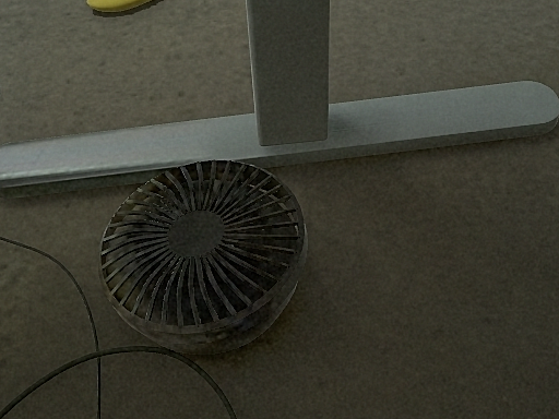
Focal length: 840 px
Tell me which of point x=549, y=345 and point x=383, y=107 sits nearer to the lens. Reply in plain English.
Point x=549, y=345, I think.
Tell me which of the floor fan at x=203, y=242 and point x=510, y=154 sits nearer to the lens. Reply in plain English.
The floor fan at x=203, y=242, I think.
Tell me which of point x=94, y=130 and point x=312, y=392 sits nearer to the lens. Reply in plain English.
Point x=312, y=392, I think.
Could you check if point x=68, y=90 is closer to the camera than 490 millimeters?
no
Quick one: depth of point x=142, y=39? Reply in plain English.
Somewhere near 1134 millimeters.
